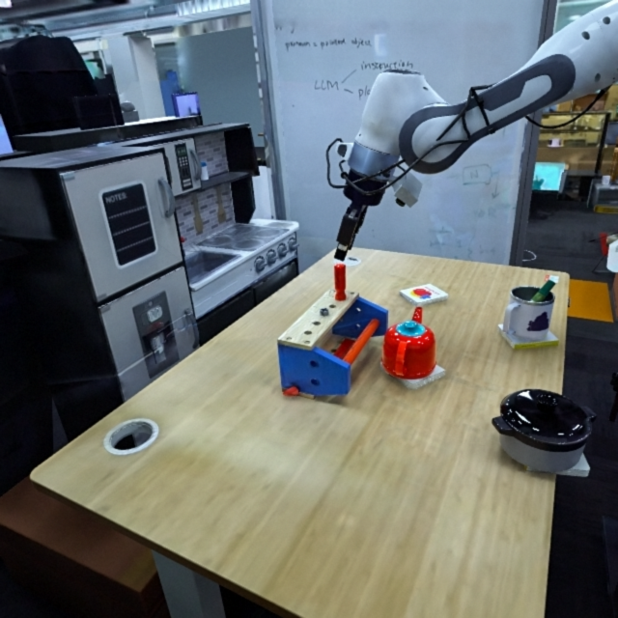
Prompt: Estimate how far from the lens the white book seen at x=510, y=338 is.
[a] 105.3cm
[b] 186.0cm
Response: [a]

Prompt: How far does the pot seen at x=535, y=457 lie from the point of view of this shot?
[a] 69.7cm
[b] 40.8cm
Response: [a]

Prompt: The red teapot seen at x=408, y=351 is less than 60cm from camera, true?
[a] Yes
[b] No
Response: [b]

